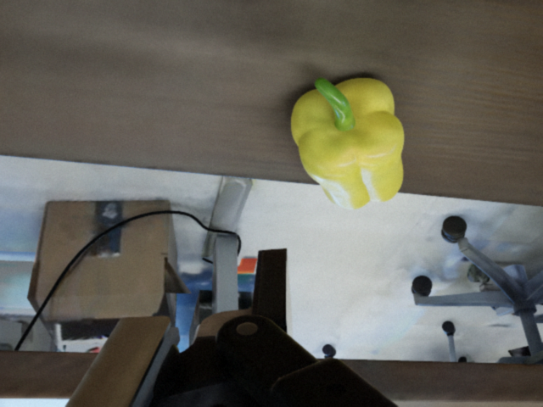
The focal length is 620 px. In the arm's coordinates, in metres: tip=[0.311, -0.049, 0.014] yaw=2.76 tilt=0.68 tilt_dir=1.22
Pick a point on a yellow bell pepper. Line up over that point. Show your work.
Yellow bell pepper: at (351, 152)
Where the gripper would land: above the picture
Error right in the picture ≈ -0.007 m
Error up in the picture ≈ -0.049 m
Picture right, in the arm's axes = (cos(yaw), sin(yaw)) = (cos(2.76), sin(2.76)) = (-0.928, 0.372)
Picture up, in the arm's axes = (-sin(yaw), cos(yaw)) = (-0.372, -0.928)
Move = error right × picture right + error up × picture up = -0.007 × (-0.928, 0.372) + (-0.049) × (-0.372, -0.928) = (0.025, 0.043) m
New position = tip + move = (0.311, -0.049) + (0.025, 0.043) = (0.336, -0.006) m
Distance to move = √(0.025² + 0.043²) = 0.050 m
Lined up before the move (within 0.02 m)? 0.050 ≥ 0.02, so no
